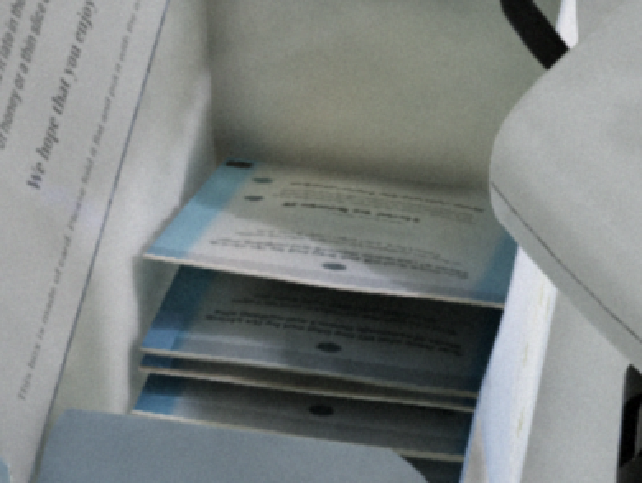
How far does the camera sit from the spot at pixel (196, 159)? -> ~734 millimetres
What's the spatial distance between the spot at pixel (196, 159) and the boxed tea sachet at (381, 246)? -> ~52 millimetres
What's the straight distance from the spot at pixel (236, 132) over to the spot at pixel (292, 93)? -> ~17 millimetres
